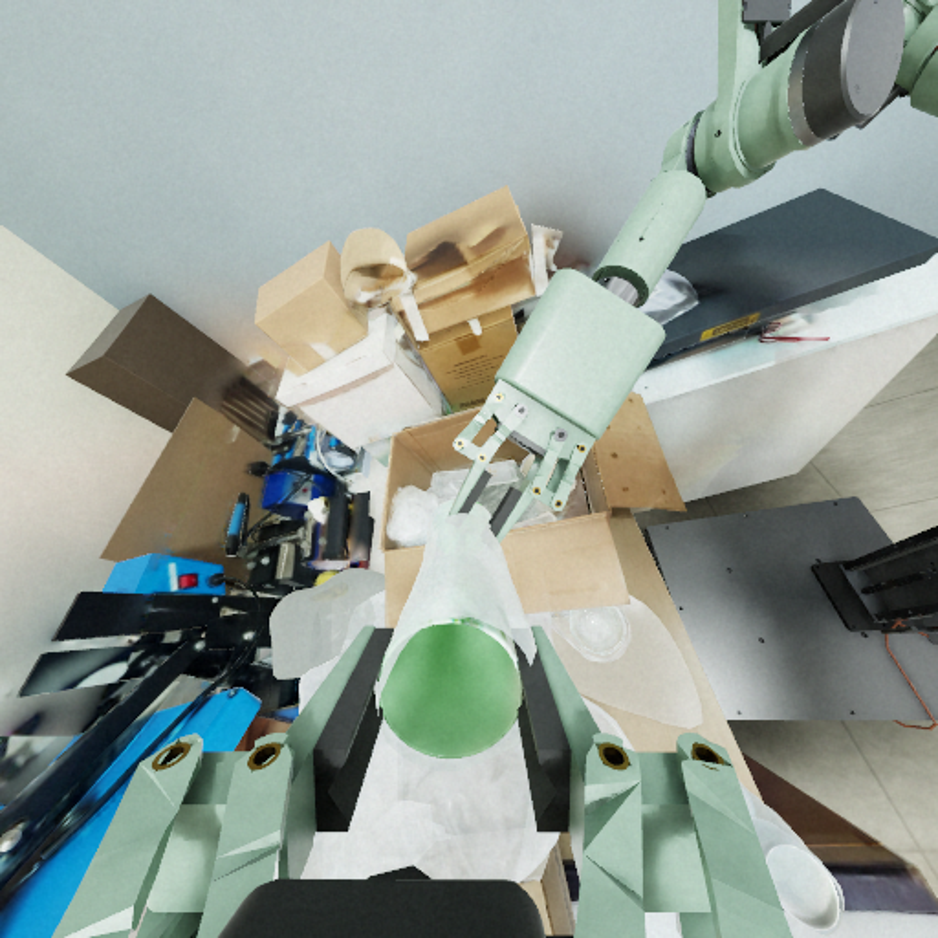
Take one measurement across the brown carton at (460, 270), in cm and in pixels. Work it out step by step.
True size: about 31.1 cm
Edge pixels: (390, 303), (548, 229)
Size in pixels = sqrt((548 - 390)^2 + (303 - 229)^2) = 174 px
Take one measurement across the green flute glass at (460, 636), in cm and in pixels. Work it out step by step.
True size: about 4.8 cm
Edge pixels: (397, 625), (536, 651)
Size in pixels = sqrt((536 - 397)^2 + (651 - 625)^2) = 141 px
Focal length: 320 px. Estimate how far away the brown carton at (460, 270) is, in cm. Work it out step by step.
Depth = focal length * true size / size in pixels = 320 * 31.1 / 174 = 57.2 cm
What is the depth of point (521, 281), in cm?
62.2
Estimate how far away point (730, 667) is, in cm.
85.7
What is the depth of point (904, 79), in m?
0.312
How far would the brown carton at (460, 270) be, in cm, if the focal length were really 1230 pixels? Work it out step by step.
Depth = focal length * true size / size in pixels = 1230 * 31.1 / 174 = 219.8 cm
